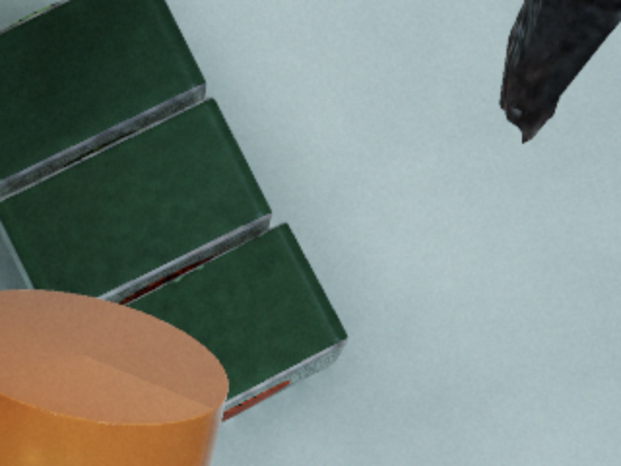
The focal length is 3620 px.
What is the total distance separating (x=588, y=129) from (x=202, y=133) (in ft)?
0.24

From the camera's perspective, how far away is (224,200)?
547 mm

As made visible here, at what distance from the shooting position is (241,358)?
54.5 cm

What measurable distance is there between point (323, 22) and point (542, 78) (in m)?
0.16

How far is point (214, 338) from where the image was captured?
21.45 inches

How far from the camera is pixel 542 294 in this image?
587mm

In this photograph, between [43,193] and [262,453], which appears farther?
[262,453]

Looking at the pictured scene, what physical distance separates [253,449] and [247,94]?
0.06m

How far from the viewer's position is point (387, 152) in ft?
1.93

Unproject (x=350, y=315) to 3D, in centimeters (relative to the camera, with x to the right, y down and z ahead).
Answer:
(0.6, 1.3, 58.5)

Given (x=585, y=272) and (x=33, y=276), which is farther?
(x=585, y=272)

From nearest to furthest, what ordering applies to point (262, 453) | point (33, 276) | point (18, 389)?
point (18, 389)
point (33, 276)
point (262, 453)

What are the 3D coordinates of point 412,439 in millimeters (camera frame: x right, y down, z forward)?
(16, 33, 582)

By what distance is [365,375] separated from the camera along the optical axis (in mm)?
583

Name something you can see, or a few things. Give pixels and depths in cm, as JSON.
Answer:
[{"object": "sushi slice", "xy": [189, 164], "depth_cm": 54.8}]

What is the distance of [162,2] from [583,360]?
0.09 metres

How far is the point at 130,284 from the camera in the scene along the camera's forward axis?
1.789 feet

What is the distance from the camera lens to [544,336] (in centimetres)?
58.6
